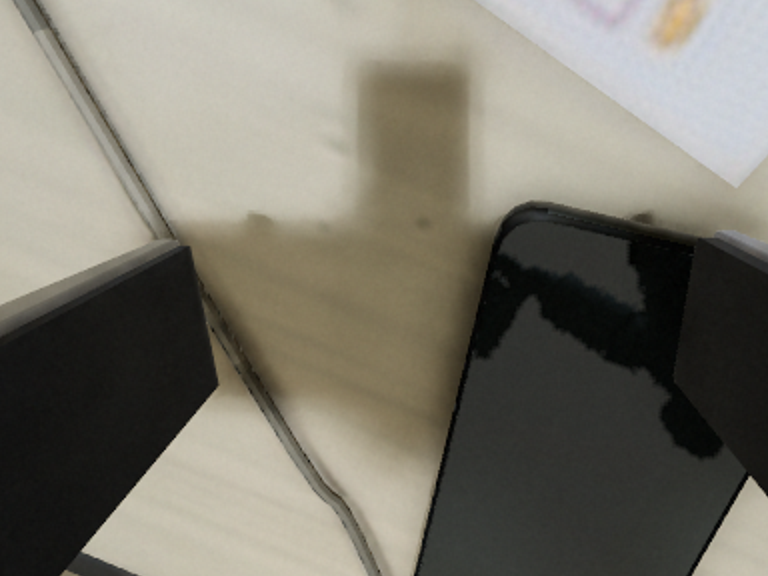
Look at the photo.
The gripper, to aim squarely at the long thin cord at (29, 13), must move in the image up.
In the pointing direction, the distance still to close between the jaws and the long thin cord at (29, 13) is 0.054 meters.
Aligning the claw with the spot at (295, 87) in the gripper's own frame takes 0.038 meters to the left and 0.040 meters up.
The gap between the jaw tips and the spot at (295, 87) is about 0.074 meters.
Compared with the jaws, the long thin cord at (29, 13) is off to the left.
